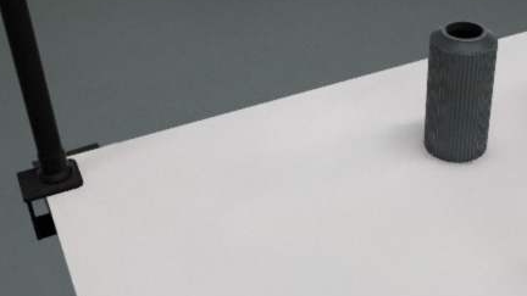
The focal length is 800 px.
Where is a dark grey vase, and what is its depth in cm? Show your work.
Position in the image: (456, 52)
Endpoints: (456, 163), (464, 20)
Apparent span = sqrt((464 - 456)^2 + (163 - 20)^2) = 143 px
Physical span: about 20.9 cm
Distance = focal length * physical span / apparent span = 800 * 20.9 / 143 = 116.9 cm
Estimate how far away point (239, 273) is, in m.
1.003
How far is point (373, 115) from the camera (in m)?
1.307
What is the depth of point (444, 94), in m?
1.132
